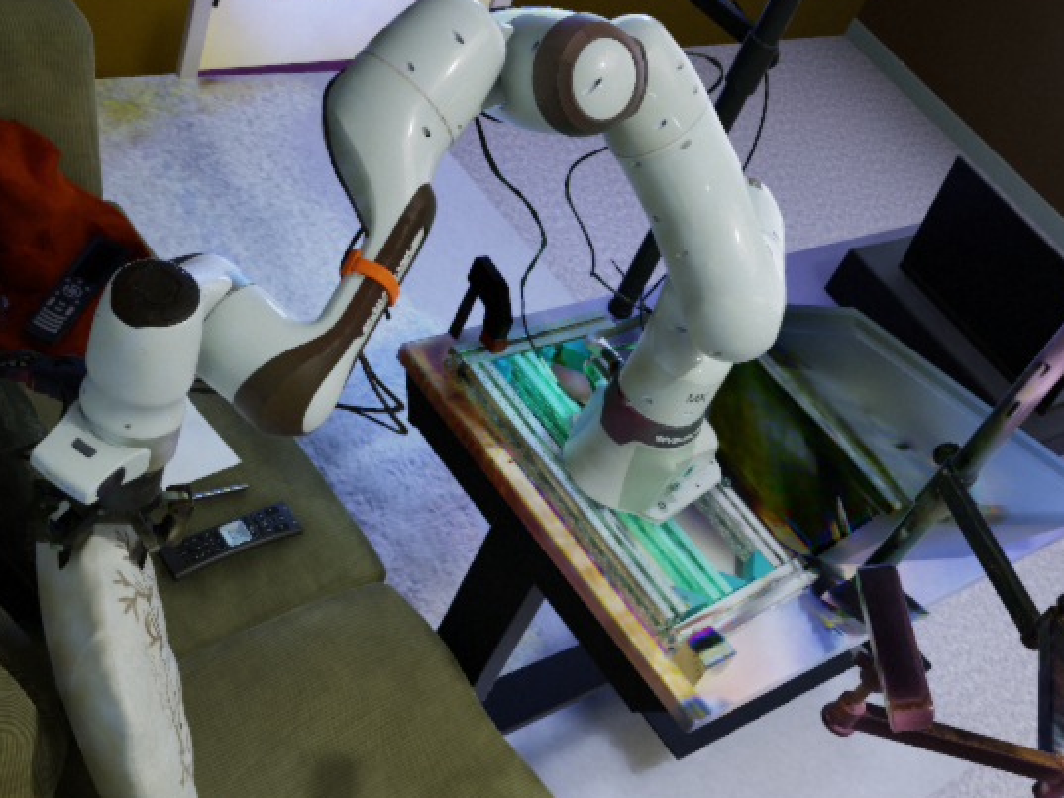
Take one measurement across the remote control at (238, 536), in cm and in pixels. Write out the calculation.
Real size ~ 19.1 cm
Opposite edges: (164, 565), (292, 516)
Size in the image = sqrt((292 - 164)**2 + (565 - 516)**2) = 137 px
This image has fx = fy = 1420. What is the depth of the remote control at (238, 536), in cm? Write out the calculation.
Depth = focal length * real size / size in the image = 1420 * 19.1 / 137 = 198.0 cm
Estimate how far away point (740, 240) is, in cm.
145.0
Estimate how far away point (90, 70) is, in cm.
206.5
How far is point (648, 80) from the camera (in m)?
1.344
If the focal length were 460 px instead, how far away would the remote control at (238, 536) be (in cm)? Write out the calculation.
Depth = focal length * real size / size in the image = 460 * 19.1 / 137 = 64.1 cm
